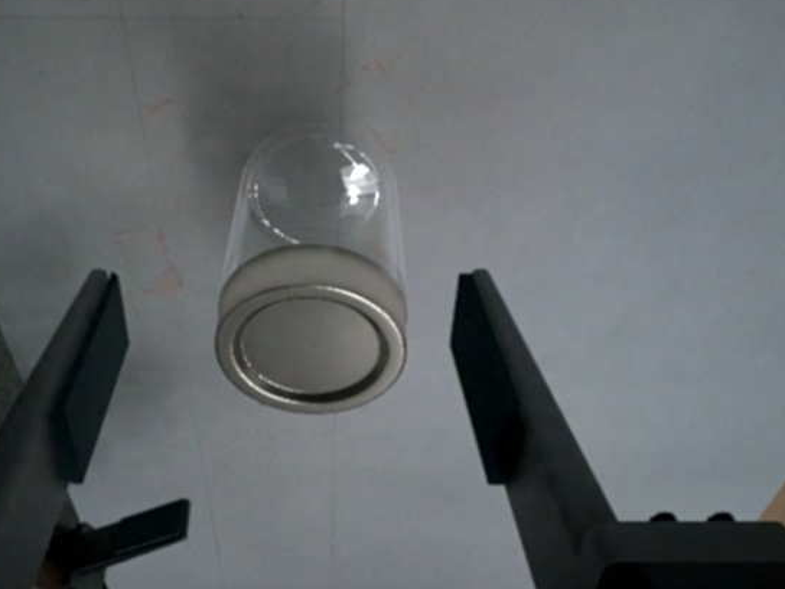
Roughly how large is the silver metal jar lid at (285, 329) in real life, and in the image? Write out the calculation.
Physical size ≈ 6.7 cm
Edges: (216, 329), (405, 329)
Size in the image = 405 - 216 = 189 px
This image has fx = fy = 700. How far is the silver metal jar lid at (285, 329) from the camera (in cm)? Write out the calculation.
Distance from the camera = focal length × physical size / size in the image = 700 × 6.7 / 189 = 24.8 cm
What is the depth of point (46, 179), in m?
0.345
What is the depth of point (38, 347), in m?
0.423
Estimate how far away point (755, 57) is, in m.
0.290
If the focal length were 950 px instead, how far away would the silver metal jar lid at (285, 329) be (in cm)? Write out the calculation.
Distance from the camera = focal length × physical size / size in the image = 950 × 6.7 / 189 = 33.7 cm
